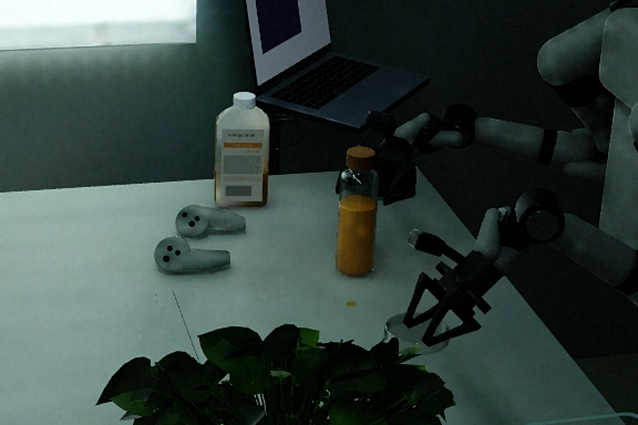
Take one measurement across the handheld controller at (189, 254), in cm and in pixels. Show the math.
True span ≈ 13.2 cm
Opposite edges: (154, 254), (230, 254)
Apparent span = 230 - 154 = 76 px
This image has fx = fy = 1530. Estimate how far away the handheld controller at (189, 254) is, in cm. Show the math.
Depth = focal length * true span / apparent span = 1530 * 13.2 / 76 = 265.7 cm
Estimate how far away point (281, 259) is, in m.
2.70
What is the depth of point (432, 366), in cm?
237.5
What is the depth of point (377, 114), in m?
2.62
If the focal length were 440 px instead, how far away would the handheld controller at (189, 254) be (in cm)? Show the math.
Depth = focal length * true span / apparent span = 440 * 13.2 / 76 = 76.4 cm
